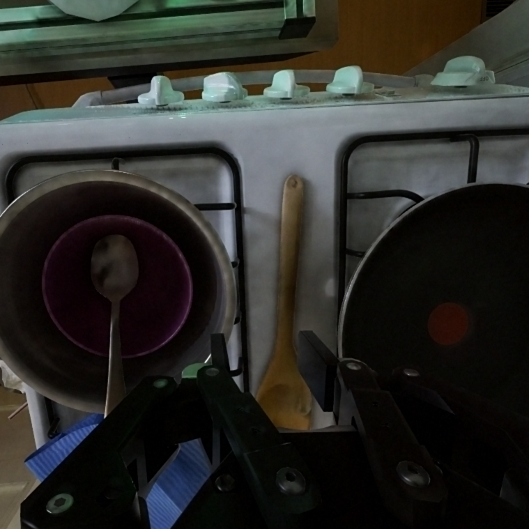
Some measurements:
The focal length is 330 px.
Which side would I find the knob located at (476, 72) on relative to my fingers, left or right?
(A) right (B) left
A
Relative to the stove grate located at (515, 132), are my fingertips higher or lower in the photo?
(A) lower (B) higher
A
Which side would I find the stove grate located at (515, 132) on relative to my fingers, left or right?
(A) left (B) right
B
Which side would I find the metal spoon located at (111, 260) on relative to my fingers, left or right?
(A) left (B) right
A
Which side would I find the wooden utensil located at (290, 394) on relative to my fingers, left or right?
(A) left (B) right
B
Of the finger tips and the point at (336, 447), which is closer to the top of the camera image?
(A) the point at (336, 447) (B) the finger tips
B
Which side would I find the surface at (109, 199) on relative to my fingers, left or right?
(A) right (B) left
B
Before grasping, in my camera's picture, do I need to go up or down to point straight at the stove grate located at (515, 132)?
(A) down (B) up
B
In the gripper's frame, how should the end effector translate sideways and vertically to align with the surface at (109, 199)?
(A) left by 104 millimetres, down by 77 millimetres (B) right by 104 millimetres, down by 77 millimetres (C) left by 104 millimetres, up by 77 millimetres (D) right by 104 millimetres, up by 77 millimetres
C
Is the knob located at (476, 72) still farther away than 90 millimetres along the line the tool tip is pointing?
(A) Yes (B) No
A
